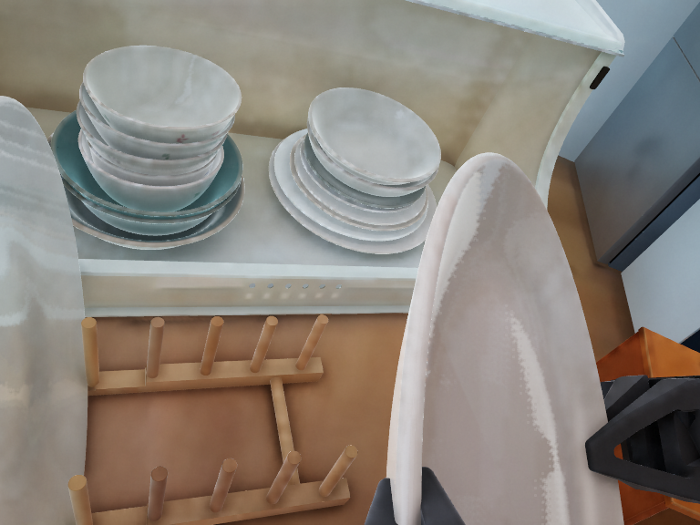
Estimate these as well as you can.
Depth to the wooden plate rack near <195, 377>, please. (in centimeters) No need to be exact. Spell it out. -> forty-four centimetres
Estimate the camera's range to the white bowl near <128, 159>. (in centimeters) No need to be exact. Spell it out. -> forty-three centimetres
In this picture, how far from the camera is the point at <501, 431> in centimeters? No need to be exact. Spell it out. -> twenty centimetres
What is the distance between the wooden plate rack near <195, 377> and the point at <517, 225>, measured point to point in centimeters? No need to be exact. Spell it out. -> thirty centimetres
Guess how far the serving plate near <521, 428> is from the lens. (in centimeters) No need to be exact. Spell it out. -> twenty-two centimetres
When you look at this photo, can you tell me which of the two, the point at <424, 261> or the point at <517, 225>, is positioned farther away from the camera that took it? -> the point at <517, 225>
